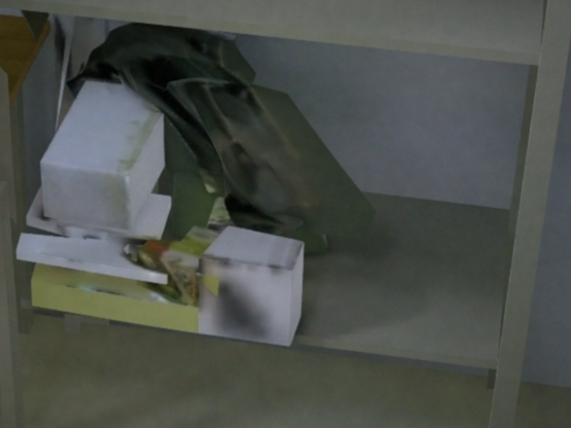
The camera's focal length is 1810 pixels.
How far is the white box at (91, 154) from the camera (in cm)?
336.1
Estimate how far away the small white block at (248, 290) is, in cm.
320.5
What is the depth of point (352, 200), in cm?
322.5
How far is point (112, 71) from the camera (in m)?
3.39
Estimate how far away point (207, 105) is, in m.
3.27
